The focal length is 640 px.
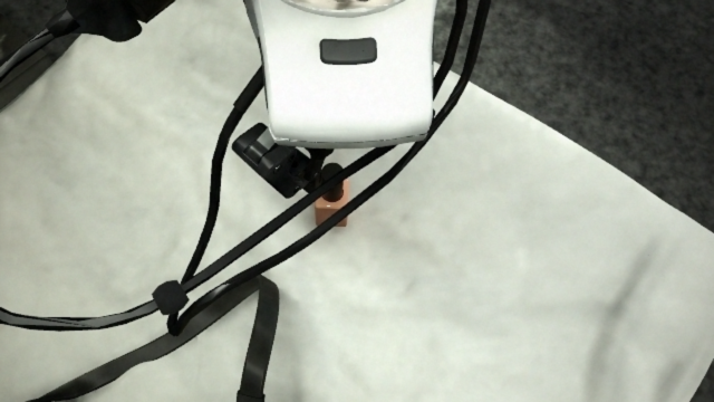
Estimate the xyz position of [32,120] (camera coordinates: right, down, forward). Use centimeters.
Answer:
(-29.0, -7.2, 57.0)

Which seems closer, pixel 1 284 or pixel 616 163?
pixel 1 284

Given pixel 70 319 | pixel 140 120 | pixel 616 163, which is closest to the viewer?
pixel 70 319

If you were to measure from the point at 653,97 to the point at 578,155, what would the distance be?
3.810 feet

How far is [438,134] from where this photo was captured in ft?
1.916

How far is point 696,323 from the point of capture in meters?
0.523

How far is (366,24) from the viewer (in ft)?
0.801

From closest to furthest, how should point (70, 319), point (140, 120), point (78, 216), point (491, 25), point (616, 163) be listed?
1. point (70, 319)
2. point (78, 216)
3. point (140, 120)
4. point (616, 163)
5. point (491, 25)

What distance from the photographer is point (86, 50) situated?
1.966 ft

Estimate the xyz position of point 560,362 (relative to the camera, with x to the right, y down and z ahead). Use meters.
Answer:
(0.162, 0.129, 0.508)

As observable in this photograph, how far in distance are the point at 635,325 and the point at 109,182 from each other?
45.6 centimetres

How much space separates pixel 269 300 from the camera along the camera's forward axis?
17.10 inches

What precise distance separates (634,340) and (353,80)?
1.267 feet

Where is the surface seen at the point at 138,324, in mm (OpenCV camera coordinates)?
(-172, 97, 503)

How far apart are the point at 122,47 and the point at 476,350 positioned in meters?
0.424

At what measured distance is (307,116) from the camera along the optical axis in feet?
0.786

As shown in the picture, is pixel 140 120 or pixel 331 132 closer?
pixel 331 132

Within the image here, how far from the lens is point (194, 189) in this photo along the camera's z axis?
55.0 centimetres

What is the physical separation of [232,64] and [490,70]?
3.618 ft

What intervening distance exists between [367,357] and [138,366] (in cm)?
17.6

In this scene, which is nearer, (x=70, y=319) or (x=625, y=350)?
(x=70, y=319)

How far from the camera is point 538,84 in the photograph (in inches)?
62.29

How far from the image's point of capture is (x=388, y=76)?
24.3 centimetres
